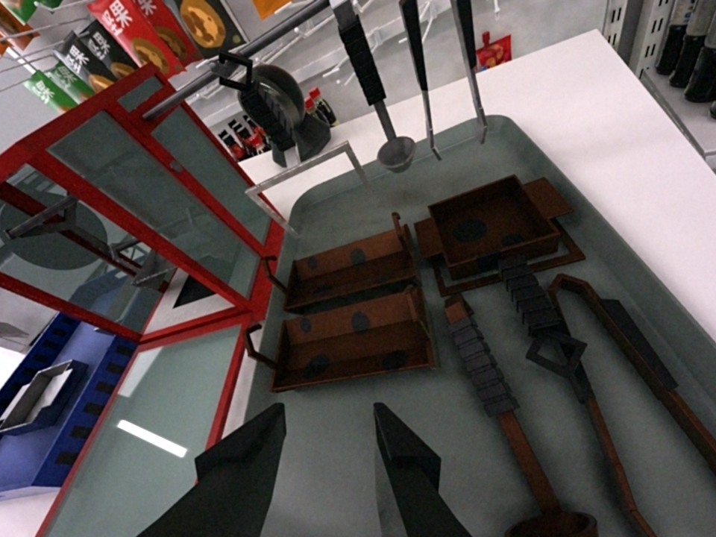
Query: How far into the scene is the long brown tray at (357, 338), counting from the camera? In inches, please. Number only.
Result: 7.8
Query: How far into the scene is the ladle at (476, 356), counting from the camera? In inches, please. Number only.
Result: 6.0
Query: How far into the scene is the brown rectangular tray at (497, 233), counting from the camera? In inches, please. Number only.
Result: 8.4
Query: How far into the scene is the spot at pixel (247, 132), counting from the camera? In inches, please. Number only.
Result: 34.5
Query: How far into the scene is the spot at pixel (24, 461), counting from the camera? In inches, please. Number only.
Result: 11.6
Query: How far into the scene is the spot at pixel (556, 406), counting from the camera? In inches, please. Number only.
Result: 5.6
